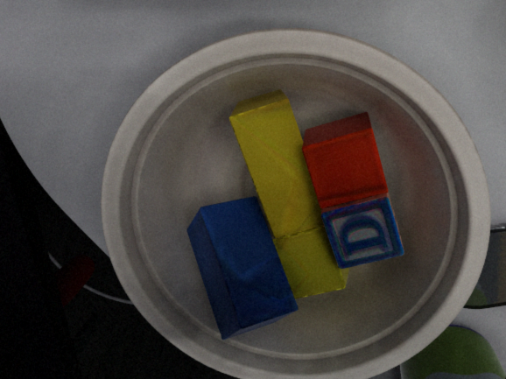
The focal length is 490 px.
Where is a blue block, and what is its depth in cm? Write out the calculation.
Position in the image: (234, 253)
Endpoints: (218, 203), (261, 327)
Apparent size = sqrt((261 - 218)^2 + (327 - 203)^2) = 131 px
Actual size ≈ 5.9 cm
Depth = focal length * actual size / apparent size = 490 * 5.9 / 131 = 22.1 cm
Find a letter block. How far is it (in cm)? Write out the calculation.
Position in the image: (369, 228)
Endpoints: (329, 240), (397, 222)
Apparent size = sqrt((397 - 329)^2 + (240 - 222)^2) = 70 px
Actual size ≈ 3.0 cm
Depth = focal length * actual size / apparent size = 490 * 3.0 / 70 = 21.0 cm
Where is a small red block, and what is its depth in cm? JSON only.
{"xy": [340, 153], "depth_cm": 20.0}
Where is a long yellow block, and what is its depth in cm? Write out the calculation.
Position in the image: (285, 204)
Endpoints: (254, 97), (301, 231)
Apparent size = sqrt((301 - 254)^2 + (231 - 97)^2) = 142 px
Actual size ≈ 6.5 cm
Depth = focal length * actual size / apparent size = 490 * 6.5 / 142 = 22.4 cm
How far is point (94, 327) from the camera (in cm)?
50.9
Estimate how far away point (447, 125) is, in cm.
17.1
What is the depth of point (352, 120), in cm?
21.4
